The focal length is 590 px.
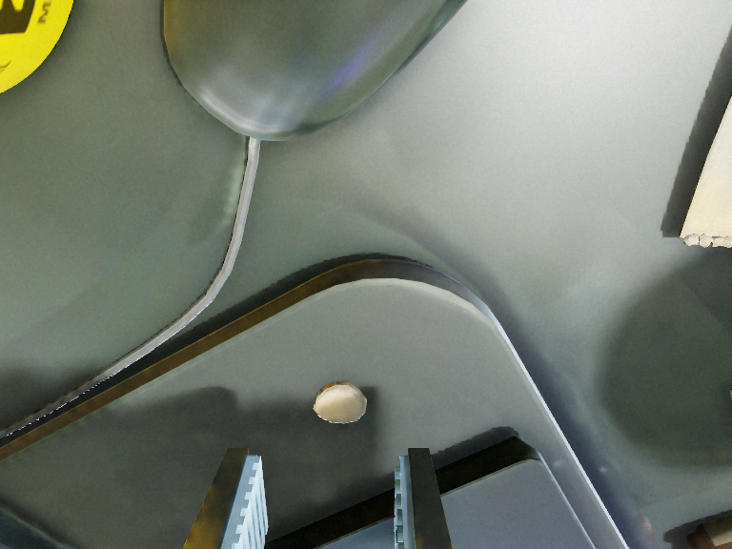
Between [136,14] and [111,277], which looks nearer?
[136,14]

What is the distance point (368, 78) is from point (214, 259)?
7.2 cm

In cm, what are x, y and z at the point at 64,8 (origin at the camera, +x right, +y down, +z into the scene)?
(-6.8, -6.0, 13.3)

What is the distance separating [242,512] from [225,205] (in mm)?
80

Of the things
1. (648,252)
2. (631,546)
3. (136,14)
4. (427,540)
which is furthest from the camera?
(631,546)

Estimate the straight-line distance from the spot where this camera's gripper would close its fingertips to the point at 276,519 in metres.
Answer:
0.06

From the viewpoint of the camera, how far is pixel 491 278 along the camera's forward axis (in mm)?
169

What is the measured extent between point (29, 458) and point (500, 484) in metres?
0.14

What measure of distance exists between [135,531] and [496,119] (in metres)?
0.16

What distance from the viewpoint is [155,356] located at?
0.18 metres

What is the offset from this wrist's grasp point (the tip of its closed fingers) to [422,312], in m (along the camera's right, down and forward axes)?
(0.023, -0.041, 0.016)

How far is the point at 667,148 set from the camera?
153 millimetres

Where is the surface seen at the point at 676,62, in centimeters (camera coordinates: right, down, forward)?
(7.6, -5.2, 14.4)

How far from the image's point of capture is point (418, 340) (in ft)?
0.51

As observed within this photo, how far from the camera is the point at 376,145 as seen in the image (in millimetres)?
154

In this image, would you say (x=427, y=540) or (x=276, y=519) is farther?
(x=276, y=519)

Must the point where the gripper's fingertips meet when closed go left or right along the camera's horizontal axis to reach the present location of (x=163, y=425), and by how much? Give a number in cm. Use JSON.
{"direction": "left", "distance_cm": 4.9}

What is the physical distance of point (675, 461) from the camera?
0.648 ft

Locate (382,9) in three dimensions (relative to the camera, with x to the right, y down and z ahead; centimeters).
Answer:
(0.3, -5.1, 11.2)

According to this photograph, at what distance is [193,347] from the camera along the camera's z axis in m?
0.17

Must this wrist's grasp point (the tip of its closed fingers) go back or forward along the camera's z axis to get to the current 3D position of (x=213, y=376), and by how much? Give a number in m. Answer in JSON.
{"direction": "forward", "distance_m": 0.025}

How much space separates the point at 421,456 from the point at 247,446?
6.3cm

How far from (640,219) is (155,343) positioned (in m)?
0.14

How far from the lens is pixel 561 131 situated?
0.496 feet

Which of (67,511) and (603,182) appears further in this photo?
(67,511)

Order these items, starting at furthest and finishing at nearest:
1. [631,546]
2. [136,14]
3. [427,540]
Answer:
[631,546]
[136,14]
[427,540]

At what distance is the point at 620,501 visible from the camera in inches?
8.09
